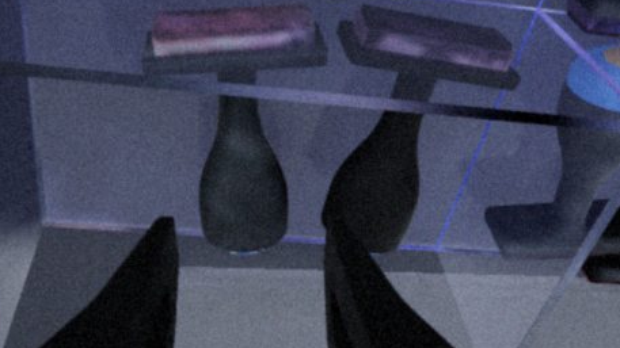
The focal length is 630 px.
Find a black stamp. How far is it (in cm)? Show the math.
Location: (255, 184)
Endpoints: (200, 174), (283, 174)
Size in the image = 283 - 200 = 83 px
True size ≈ 2.0 cm
Distance from the camera = focal length × true size / size in the image = 630 × 2.0 / 83 = 15.2 cm
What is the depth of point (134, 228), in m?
0.181
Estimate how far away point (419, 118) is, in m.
0.147
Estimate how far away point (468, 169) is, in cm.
17.5
